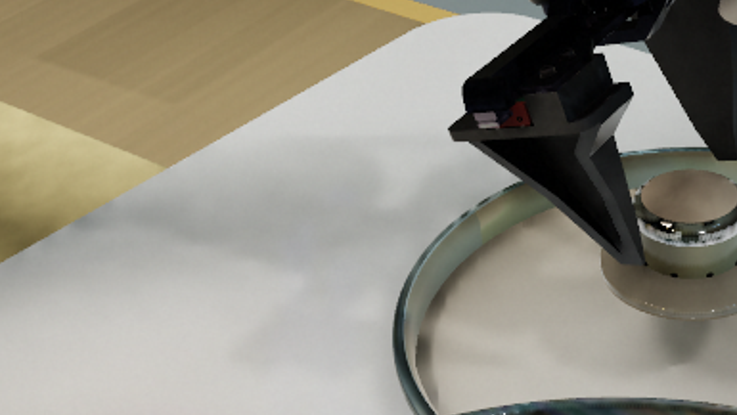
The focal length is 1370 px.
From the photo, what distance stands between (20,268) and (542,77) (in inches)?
12.82

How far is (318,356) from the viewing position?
1.893ft

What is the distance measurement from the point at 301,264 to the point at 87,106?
1825mm

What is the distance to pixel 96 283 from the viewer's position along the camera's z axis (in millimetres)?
642

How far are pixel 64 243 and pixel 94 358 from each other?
96mm

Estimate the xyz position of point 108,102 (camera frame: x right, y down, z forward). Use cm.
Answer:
(-45.2, -18.3, 239.0)

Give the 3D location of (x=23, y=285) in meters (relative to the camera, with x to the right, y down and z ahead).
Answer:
(-0.162, 0.037, 0.649)

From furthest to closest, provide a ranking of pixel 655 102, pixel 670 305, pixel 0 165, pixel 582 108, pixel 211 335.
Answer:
pixel 0 165 → pixel 655 102 → pixel 211 335 → pixel 670 305 → pixel 582 108

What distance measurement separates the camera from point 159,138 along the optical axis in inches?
88.99

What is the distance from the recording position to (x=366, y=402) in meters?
0.549

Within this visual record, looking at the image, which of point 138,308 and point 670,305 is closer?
point 670,305

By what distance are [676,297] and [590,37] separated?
11.3cm

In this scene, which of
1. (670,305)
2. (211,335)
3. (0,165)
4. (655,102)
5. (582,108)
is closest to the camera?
(582,108)

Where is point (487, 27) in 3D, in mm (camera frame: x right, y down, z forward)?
(70, -107, 809)

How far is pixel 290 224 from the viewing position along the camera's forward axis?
662 mm

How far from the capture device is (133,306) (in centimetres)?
62.4

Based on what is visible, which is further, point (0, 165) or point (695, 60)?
point (0, 165)

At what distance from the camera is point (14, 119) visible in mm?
829

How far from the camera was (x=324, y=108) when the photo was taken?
0.753m

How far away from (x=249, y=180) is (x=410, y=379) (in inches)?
8.05

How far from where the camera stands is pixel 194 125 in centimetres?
228.3

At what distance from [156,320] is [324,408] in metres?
0.104
